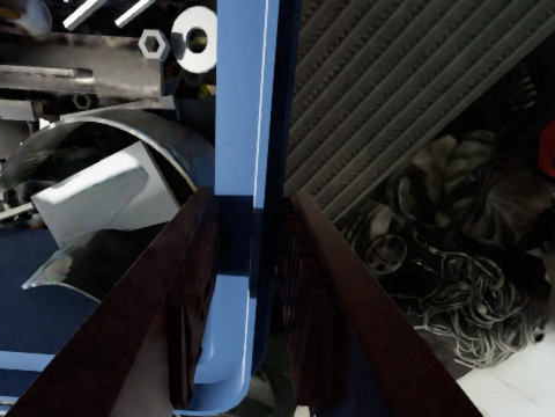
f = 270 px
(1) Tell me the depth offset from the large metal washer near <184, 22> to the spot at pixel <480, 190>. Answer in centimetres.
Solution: 37.0 cm
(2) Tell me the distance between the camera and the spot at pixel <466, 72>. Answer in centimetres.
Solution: 18.6 cm
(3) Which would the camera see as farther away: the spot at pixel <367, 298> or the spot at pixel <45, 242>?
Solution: the spot at pixel <45, 242>
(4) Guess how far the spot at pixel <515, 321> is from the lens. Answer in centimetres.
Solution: 45.4 cm
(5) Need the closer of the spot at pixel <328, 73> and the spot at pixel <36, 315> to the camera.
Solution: the spot at pixel <36, 315>
